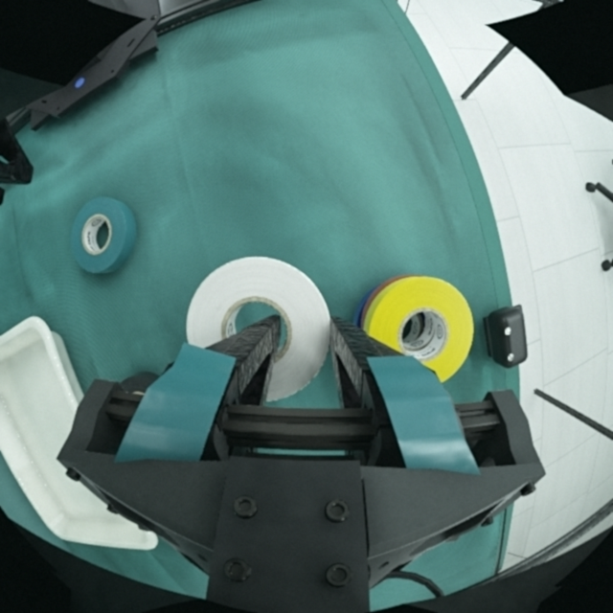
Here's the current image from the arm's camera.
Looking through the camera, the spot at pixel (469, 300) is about 253mm away.
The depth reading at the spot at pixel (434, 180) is 242mm.
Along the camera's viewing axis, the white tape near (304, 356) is 157mm out.
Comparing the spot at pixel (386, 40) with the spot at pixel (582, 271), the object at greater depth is the spot at pixel (582, 271).
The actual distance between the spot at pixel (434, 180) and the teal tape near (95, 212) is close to 310mm.
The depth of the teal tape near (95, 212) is 228mm.
